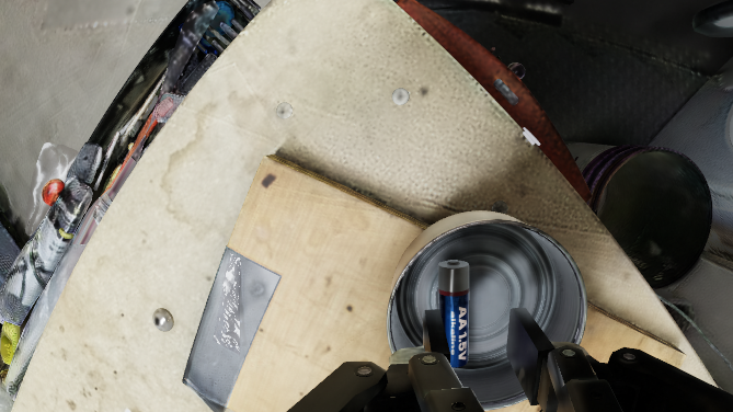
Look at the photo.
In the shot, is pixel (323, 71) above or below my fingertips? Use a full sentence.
In the shot, pixel (323, 71) is above the fingertips.

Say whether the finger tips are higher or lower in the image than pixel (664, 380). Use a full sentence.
The finger tips are higher in the image.

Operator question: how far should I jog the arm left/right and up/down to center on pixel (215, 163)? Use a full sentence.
Centering the claw on pixel (215, 163) means moving it 124 mm to the left and 64 mm up.

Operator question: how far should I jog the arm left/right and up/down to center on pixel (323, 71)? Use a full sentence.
Centering the claw on pixel (323, 71) means moving it 65 mm to the left and 107 mm up.

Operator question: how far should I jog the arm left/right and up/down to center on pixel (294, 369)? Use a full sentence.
Centering the claw on pixel (294, 369) means moving it 84 mm to the left and 41 mm down.

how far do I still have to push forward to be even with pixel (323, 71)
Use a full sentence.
Pixel (323, 71) lies ahead of the gripper tips, along the gripper axis, by 63 mm.

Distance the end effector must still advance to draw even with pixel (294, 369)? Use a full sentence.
The remaining forward travel before the fingers are even with pixel (294, 369) is 41 mm.

